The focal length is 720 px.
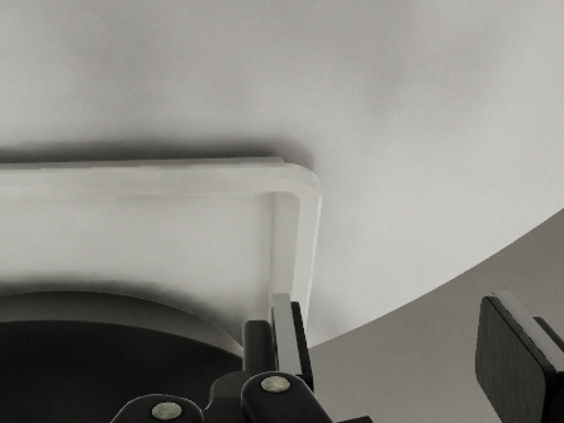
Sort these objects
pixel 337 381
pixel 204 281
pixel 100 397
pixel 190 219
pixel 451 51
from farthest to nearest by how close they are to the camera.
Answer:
pixel 337 381 → pixel 204 281 → pixel 190 219 → pixel 100 397 → pixel 451 51

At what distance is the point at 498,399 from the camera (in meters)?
0.16

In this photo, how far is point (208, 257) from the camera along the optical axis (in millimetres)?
340

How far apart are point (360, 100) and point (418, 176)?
2.11 inches

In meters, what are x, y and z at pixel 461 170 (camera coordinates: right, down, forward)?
(0.075, -0.017, 0.308)

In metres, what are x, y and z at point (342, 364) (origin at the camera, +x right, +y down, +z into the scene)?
(0.060, 0.151, 0.713)

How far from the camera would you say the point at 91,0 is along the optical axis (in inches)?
9.05

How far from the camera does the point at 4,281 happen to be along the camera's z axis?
1.134 ft

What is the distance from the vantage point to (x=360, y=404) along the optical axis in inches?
27.08

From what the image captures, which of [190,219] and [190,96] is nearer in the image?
[190,96]

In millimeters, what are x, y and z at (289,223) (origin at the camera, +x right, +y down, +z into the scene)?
(3, 5, 292)

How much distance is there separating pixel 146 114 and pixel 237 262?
0.329ft

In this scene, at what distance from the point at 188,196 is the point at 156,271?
2.34 inches

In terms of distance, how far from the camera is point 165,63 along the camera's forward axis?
0.25 metres

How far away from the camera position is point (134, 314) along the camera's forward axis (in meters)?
0.34

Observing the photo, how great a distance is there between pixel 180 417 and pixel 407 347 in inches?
25.13

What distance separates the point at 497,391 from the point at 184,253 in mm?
200

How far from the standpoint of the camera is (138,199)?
30.3cm

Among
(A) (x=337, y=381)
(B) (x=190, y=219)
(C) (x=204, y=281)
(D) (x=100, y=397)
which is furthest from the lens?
(A) (x=337, y=381)

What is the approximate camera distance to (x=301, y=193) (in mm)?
271

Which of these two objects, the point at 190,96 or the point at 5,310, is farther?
the point at 5,310

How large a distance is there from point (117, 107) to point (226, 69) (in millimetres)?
44
